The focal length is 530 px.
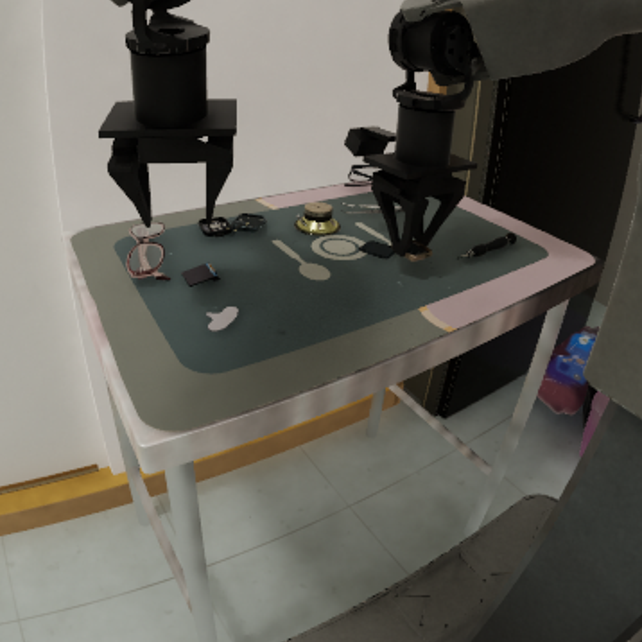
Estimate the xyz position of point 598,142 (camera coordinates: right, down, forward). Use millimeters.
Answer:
(653, -381, 1065)

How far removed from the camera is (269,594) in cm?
83.6

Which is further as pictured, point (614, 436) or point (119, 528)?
point (119, 528)

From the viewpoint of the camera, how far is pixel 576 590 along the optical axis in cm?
35.2

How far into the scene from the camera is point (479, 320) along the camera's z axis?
1.662ft

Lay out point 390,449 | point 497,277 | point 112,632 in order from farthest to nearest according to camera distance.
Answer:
1. point 390,449
2. point 112,632
3. point 497,277

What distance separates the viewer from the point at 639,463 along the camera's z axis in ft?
0.950

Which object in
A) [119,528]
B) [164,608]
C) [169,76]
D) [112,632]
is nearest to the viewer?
[169,76]

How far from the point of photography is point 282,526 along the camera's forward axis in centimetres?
96.3

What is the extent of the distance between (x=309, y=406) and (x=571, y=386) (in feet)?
3.286

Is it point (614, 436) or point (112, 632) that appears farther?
point (112, 632)

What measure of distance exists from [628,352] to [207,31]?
0.343m

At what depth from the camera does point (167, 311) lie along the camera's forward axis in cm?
48.5

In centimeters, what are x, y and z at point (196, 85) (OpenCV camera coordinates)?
(-8.7, -16.6, 34.1)

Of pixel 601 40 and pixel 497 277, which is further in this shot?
pixel 497 277

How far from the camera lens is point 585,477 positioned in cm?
32.9

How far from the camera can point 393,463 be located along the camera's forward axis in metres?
1.116

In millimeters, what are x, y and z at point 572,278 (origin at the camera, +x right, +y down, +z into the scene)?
(304, -40, 591)

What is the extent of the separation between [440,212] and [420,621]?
0.485 meters

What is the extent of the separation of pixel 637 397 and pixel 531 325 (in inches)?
41.33

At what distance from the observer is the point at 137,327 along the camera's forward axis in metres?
0.459

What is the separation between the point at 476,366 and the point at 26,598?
1025 millimetres

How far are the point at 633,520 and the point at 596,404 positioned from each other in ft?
2.643
